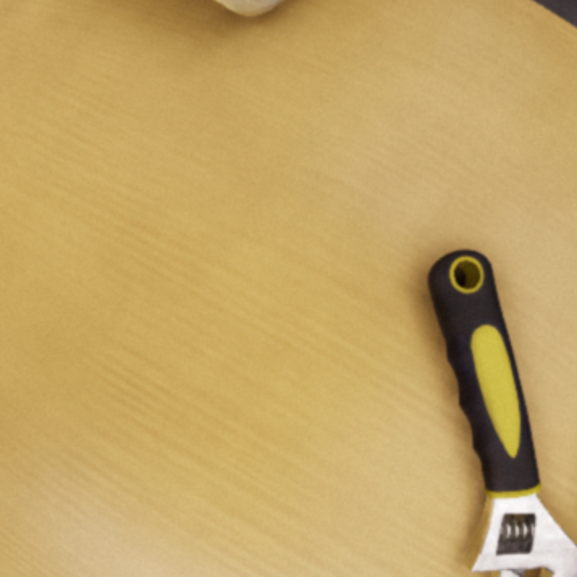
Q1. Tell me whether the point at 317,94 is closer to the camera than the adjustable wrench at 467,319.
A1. No.

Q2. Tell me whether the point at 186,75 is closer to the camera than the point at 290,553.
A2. No.

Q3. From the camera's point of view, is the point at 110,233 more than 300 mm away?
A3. No.

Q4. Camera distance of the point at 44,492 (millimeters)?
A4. 199 mm.

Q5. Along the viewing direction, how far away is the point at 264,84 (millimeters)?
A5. 222 mm.

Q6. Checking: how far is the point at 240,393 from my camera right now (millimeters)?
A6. 203 mm.

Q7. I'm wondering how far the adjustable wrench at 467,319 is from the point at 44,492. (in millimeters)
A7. 201 mm.

